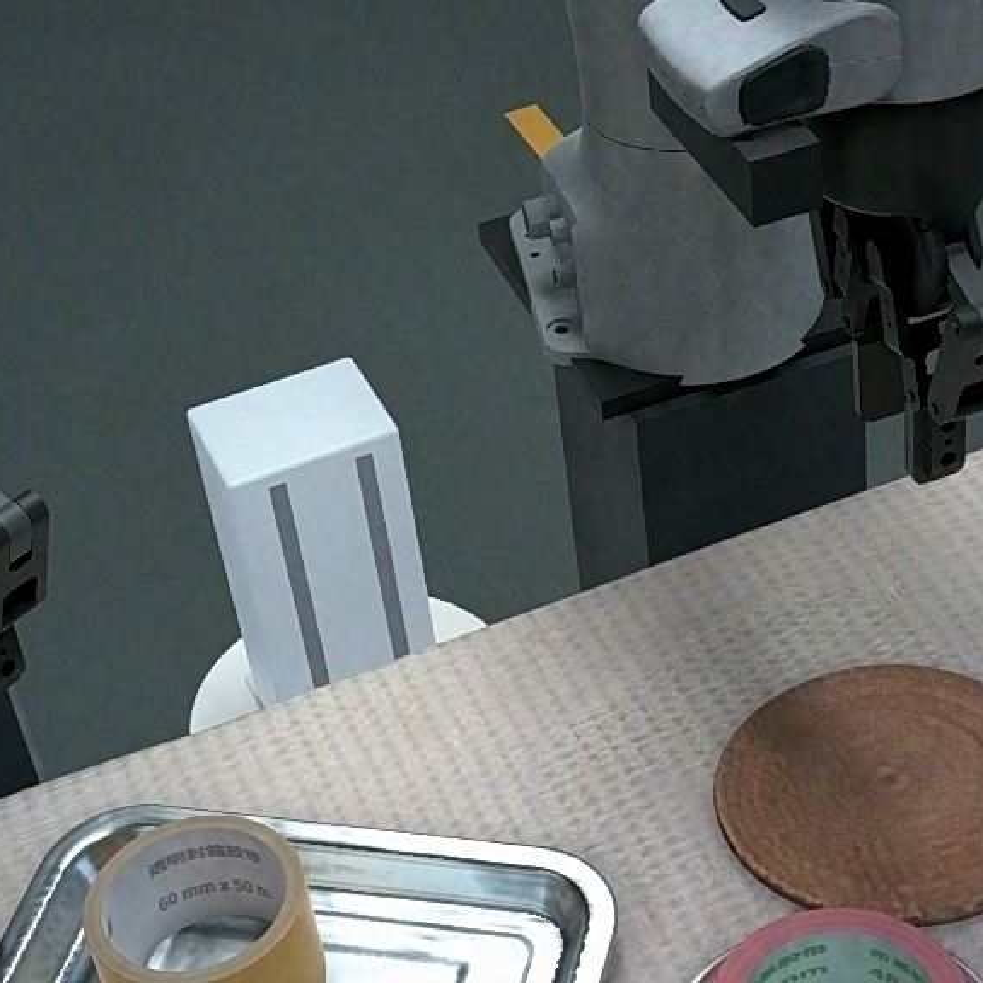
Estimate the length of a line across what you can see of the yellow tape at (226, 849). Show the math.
True size: about 9.4 cm
Opposite edges: (85, 898), (310, 898)
Size in pixels = 310 - 85 = 225 px
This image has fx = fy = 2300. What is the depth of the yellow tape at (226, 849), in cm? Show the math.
Distance from the camera = focal length * true size / size in pixels = 2300 * 9.4 / 225 = 96.1 cm
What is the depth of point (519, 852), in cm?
99.6
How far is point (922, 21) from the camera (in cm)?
73.2
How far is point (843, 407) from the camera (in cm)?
130.8
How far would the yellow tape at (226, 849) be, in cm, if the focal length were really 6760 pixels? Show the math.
Distance from the camera = focal length * true size / size in pixels = 6760 * 9.4 / 225 = 282.4 cm
